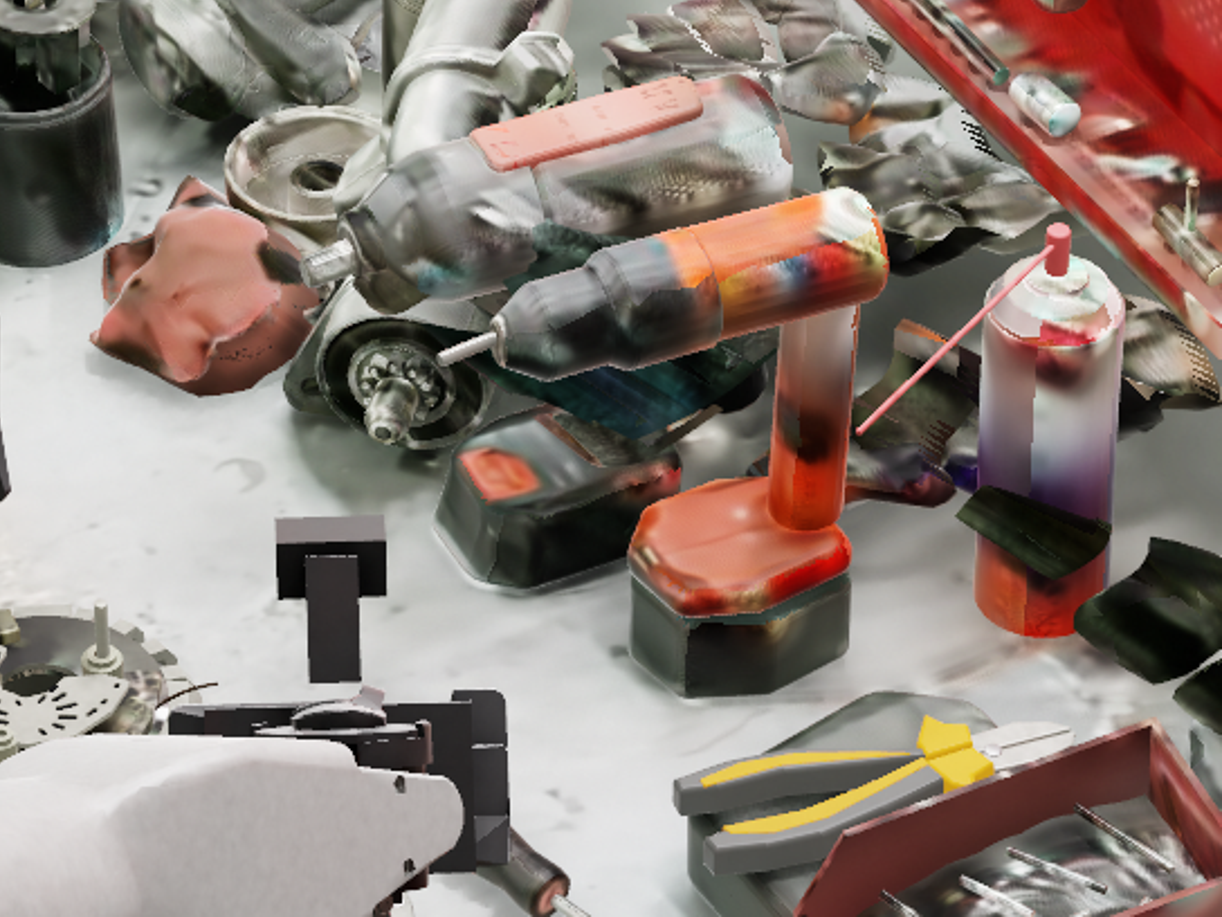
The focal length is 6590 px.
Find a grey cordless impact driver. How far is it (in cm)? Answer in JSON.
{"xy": [459, 221], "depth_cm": 271.4}
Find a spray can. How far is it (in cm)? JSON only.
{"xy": [1045, 311], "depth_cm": 270.6}
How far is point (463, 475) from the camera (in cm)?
284.3
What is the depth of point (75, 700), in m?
2.672
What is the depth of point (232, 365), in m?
2.941
